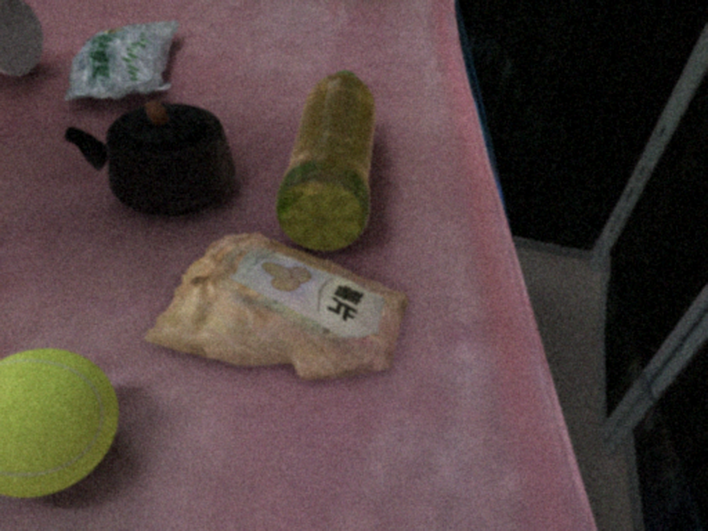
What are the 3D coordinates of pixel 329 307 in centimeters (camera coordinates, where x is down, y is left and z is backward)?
(2.6, 1.5, -33.5)

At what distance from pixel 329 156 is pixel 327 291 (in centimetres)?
9.6

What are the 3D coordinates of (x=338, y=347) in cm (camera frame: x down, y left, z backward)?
(4.9, 0.9, -32.5)

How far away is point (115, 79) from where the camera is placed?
0.526 m

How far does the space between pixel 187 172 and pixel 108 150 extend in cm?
6.1

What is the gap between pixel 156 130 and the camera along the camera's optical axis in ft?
1.293

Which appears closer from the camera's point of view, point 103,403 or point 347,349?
point 103,403

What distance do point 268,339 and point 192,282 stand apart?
62 mm

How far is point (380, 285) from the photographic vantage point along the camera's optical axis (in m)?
0.370

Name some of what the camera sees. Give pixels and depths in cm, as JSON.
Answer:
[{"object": "yellow green drink bottle", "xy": [328, 180], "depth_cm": 35.8}, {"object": "black container", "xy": [203, 165], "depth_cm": 40.2}, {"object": "beige snack bag", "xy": [278, 288], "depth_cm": 33.4}, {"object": "small disk", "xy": [148, 127], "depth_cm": 39.6}, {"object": "snack packet", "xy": [93, 73], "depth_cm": 52.7}]

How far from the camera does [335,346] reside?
12.81 inches

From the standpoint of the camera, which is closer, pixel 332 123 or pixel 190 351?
pixel 190 351

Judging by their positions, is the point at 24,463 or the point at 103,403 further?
the point at 103,403

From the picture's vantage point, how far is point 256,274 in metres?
0.337

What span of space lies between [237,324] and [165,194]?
0.134 metres

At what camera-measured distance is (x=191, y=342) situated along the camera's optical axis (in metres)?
0.321

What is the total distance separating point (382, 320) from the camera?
1.125 feet

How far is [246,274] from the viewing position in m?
0.336
